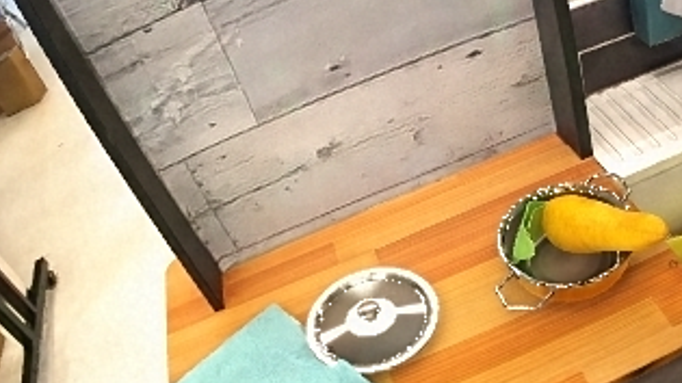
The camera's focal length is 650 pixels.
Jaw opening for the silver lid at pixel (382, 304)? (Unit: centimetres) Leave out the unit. 9.8
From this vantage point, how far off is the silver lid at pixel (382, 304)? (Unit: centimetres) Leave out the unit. 48.1
